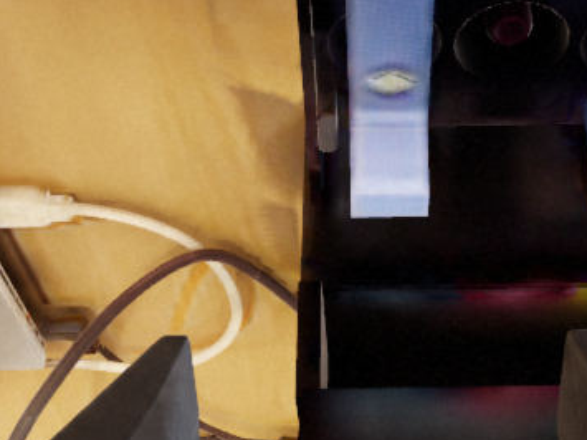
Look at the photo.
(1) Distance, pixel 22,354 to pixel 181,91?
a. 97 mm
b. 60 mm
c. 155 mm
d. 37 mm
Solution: c
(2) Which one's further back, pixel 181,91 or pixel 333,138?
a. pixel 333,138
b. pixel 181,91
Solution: b
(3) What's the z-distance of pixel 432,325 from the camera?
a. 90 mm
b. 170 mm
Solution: b
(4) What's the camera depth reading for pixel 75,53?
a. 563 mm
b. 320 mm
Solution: b
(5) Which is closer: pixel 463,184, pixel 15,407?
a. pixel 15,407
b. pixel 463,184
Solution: b
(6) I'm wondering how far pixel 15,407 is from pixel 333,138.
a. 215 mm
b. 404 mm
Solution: b
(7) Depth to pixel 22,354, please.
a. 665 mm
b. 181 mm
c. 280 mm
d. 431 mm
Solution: d
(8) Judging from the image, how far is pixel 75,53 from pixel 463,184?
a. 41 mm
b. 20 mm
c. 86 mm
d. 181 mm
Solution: d
